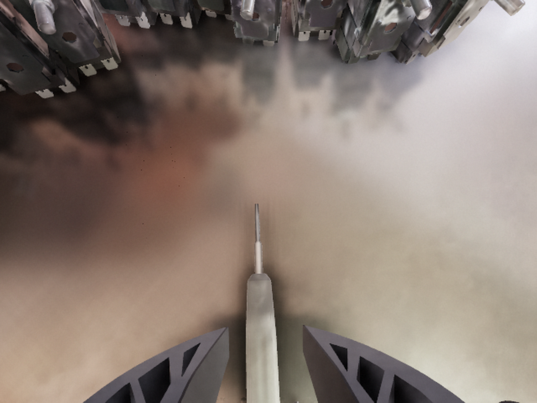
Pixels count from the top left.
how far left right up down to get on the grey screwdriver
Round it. Left: 0 centimetres, then up: 1 centimetre.
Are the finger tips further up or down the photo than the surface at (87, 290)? In the photo, the finger tips appear further down.
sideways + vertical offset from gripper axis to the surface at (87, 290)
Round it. Left: 8 centimetres, then up: 1 centimetre.
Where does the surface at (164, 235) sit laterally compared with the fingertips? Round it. Left: 5 centimetres.
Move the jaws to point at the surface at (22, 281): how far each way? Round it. Left: 11 centimetres, then up: 2 centimetres.
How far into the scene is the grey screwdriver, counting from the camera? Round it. 12 centimetres.
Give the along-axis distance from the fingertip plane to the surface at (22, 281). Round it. 3 centimetres.
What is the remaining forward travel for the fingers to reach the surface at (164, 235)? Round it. 4 centimetres.
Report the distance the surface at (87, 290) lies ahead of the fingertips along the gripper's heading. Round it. 3 centimetres.
